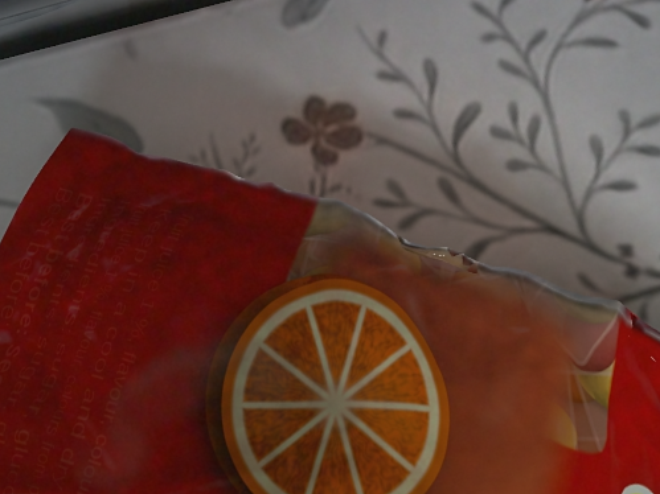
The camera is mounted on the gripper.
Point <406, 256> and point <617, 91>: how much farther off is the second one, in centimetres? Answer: The gap is 6.3 cm.
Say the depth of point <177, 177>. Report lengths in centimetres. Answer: Somewhere near 17.6 cm.
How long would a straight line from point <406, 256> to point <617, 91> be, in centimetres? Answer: Straight line: 9.5 cm.
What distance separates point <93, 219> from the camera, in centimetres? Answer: I'd say 17.0 cm.
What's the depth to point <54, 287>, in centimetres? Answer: Around 16.5 cm.
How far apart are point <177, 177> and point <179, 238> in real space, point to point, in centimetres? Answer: That's roughly 1.7 cm.
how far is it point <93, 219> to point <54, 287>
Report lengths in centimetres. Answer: ~1.4 cm
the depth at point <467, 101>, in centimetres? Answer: I'd say 23.3 cm.
